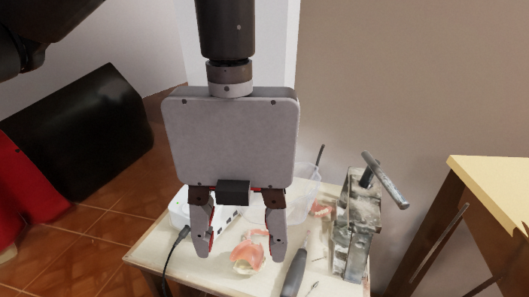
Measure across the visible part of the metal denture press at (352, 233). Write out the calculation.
Actual size: about 20.1 cm
Opposite edges: (331, 272), (385, 173)
Apparent size = sqrt((385 - 331)^2 + (272 - 173)^2) = 113 px
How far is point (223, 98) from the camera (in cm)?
24.6
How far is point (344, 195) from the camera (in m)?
0.57
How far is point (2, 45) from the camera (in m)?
0.21
